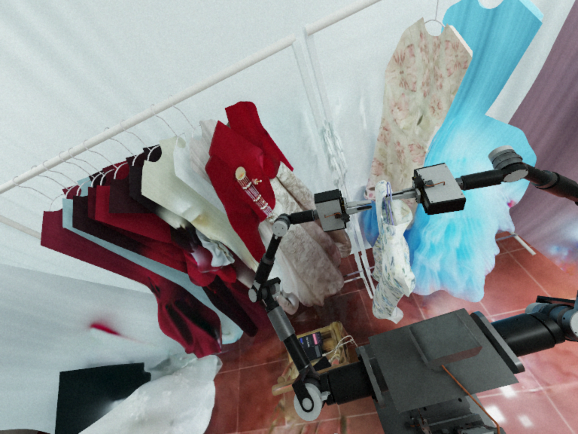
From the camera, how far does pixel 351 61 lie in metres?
0.92

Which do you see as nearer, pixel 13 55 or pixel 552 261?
pixel 13 55

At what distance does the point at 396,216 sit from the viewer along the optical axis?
0.71 metres

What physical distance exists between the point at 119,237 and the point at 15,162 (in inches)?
26.73

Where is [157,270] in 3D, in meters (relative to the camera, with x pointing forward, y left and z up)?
(1.144, 0.700, -0.287)

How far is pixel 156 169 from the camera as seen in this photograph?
2.695ft

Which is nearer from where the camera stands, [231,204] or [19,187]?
[231,204]

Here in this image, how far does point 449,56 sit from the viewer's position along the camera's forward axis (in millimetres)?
618

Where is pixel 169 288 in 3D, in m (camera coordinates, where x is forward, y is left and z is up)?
(1.303, 0.725, -0.437)

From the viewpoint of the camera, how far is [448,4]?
85.7cm

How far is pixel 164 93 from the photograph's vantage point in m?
0.94

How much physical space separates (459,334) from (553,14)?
1541 mm

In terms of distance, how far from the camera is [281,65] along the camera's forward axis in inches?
35.69

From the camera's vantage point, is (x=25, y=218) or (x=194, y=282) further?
(x=25, y=218)

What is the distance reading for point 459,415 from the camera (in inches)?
27.39

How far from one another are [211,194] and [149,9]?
65.9cm

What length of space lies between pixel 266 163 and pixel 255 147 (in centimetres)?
11.1
